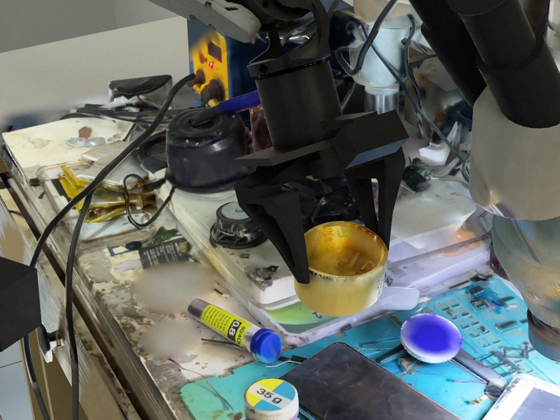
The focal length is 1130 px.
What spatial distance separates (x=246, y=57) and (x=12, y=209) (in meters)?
0.302

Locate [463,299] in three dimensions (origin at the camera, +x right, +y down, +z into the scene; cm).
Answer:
(15.8, 7.8, 97.9)

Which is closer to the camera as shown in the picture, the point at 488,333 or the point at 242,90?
the point at 488,333

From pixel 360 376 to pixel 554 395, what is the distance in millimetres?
147

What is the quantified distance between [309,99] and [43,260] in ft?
1.398

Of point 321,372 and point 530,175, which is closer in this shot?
point 530,175

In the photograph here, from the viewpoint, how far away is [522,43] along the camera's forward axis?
0.589 m

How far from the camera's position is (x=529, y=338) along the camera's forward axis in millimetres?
772

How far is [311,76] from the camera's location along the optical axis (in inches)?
32.26

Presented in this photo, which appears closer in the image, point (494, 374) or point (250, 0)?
point (250, 0)

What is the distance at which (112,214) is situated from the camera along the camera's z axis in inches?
42.97

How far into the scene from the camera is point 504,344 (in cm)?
92.6

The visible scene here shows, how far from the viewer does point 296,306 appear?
0.960m

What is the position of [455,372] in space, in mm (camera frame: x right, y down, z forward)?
(139, 128, 897)

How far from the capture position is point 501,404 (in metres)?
0.842

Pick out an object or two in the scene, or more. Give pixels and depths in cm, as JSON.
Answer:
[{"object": "grey flat strip", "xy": [470, 361], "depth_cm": 90.1}, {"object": "solder tube", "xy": [234, 323], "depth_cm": 92.5}, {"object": "black cables", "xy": [75, 395], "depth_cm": 100.5}, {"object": "yellow tub", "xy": [360, 257], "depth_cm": 89.5}]

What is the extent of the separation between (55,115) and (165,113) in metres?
0.318

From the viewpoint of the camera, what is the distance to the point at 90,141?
124.0 cm
